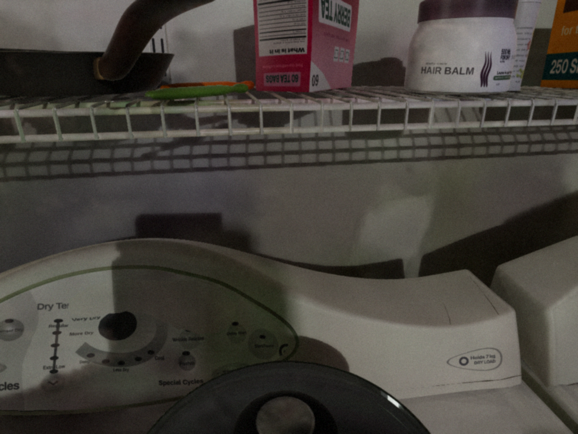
Prompt: What is the direct line distance between the green-handled utensil at (177, 91) and the black frying pan at (36, 69)? Answer in a sentence.
Response: Measured in 3D, the distance from the green-handled utensil at (177, 91) to the black frying pan at (36, 69) is 10.5 cm.

Prompt: What's the depth to the point at (159, 302)? Answer in a sentence.
Response: The picture puts the point at (159, 302) at a depth of 37.7 cm.

Prompt: Pick the farther one: the white jar at (479, 60) or the black frying pan at (36, 69). Answer in a sentence.
Response: Of the white jar at (479, 60) and the black frying pan at (36, 69), the one farther from the camera is the white jar.

Prompt: Distance of the point at (494, 114) from the lens? Answer in a sentence.
Response: The picture puts the point at (494, 114) at a depth of 70.1 cm.

Prompt: What's the z-distance of the point at (230, 143) from the camera? Answer in a sentence.
Response: The distance between the camera and the point at (230, 143) comes out to 62.8 cm.

Prompt: Is the green-handled utensil at (177, 91) nearer to the camera than the point at (185, 214), or the other way round? Answer in a sentence.
Response: When the point at (185, 214) and the green-handled utensil at (177, 91) are compared by distance to the camera, the closer is the green-handled utensil at (177, 91).

Prompt: From the point at (86, 146), how far is the white jar at (479, 60)? Answer in a sentence.
Response: The estimated distance from the white jar at (479, 60) to the point at (86, 146) is 55.1 cm.

